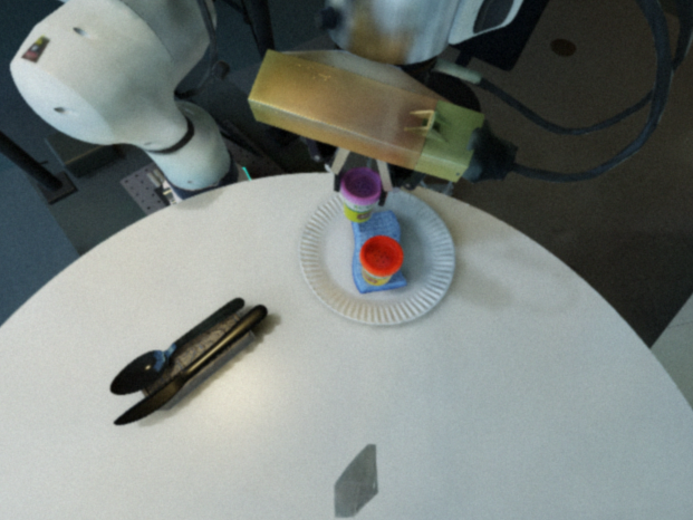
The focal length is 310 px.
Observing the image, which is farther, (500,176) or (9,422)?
(9,422)

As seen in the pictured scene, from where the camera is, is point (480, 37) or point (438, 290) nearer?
point (438, 290)

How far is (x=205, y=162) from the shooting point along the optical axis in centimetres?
47.2

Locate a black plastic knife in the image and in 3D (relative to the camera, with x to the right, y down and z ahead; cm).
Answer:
(160, 397), at (-20.0, 14.7, 32.5)

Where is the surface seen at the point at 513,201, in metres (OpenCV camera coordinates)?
(1.010, -0.354, 1.879)

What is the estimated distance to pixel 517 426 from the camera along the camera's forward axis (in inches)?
14.17

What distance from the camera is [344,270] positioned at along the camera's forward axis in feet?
1.415

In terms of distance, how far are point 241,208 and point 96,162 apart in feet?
1.712

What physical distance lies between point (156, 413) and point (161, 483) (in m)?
0.070

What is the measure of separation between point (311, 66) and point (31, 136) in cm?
101.4

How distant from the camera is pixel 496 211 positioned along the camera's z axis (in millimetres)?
1841

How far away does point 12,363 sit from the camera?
1.189ft

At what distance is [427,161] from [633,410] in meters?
0.431

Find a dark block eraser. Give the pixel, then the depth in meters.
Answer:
(193, 353), 0.350 meters

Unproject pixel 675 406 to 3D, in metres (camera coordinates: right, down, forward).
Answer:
(0.400, 0.179, 0.378)

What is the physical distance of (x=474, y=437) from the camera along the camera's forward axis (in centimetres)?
35.3

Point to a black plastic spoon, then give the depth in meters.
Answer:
(140, 375), 0.333 meters

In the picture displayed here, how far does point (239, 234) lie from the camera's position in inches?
17.81

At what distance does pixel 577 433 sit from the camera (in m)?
0.360
